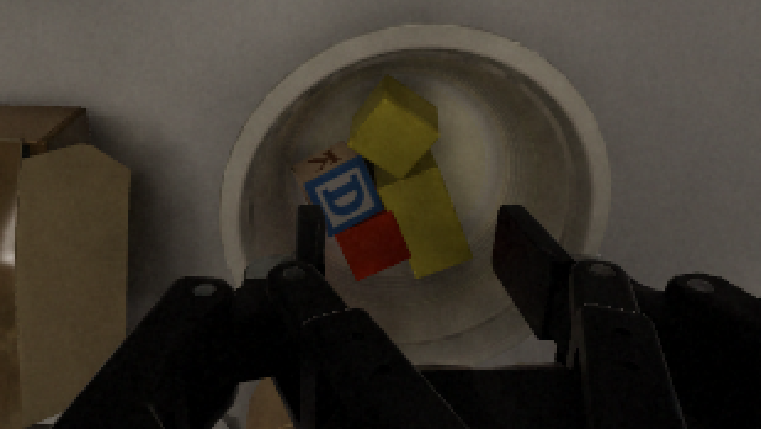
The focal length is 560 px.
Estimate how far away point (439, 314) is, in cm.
26.7
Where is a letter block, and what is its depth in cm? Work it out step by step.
Position in the image: (331, 168)
Edges: (320, 152), (356, 221)
Apparent size = √((356 - 320)² + (221 - 152)²) = 78 px
True size ≈ 3.6 cm
Depth = focal length · true size / apparent size = 560 · 3.6 / 78 = 25.8 cm
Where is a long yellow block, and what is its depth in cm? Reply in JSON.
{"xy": [437, 252], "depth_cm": 25.8}
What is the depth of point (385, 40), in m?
0.196
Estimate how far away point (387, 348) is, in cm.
9.0
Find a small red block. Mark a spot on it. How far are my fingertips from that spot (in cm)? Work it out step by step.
Where the fingertips would meet: pixel (407, 228), depth ≈ 17.0 cm
Small red block: pixel (378, 240), depth ≈ 25.3 cm
Forward = object depth - fingertip depth = 25.3 - 17.0 = 8.3 cm
Right of the fingertips ≈ 0.0 cm
Down from the fingertips ≈ 1.3 cm
Total distance = √(forward² + right² + down²) = √(8.3² + 0.0² + 1.3²) = 8.4 cm
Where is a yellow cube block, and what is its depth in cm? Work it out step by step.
Position in the image: (392, 112)
Edges: (372, 162), (418, 94)
Apparent size = √((418 - 372)² + (162 - 94)²) = 82 px
True size ≈ 3.6 cm
Depth = focal length · true size / apparent size = 560 · 3.6 / 82 = 24.6 cm
